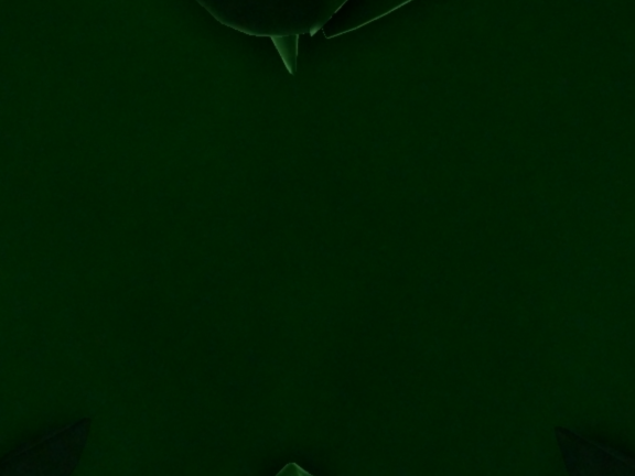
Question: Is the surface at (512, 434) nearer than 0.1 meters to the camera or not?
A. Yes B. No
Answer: A.

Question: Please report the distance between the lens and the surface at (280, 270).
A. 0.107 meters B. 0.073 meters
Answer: B.

